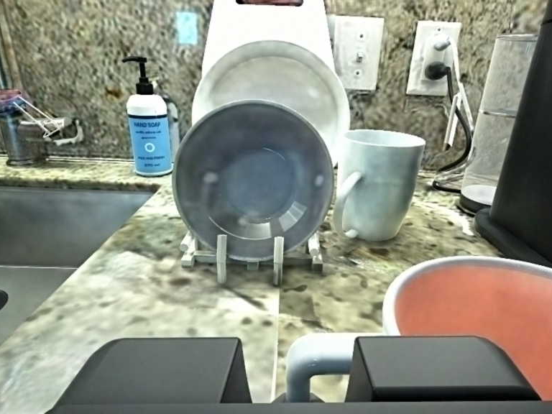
[INFO] viewer distance to the blue soap bottle at <151, 159>: 58 cm
[INFO] the point at <20, 131> camera range: 60 cm
[INFO] the white mug at <375, 156> depth: 34 cm
[INFO] extra depth of the point at <297, 67> over the dish at <231, 190>: 14 cm
[INFO] Distance (the point at <532, 302>, the blue soap bottle at <151, 159>): 55 cm
[INFO] depth offset the point at <117, 233> relative to the point at <198, 134>: 8 cm
[INFO] farther from lens, the point at <540, 128> or the point at <448, 99>: the point at <448, 99>
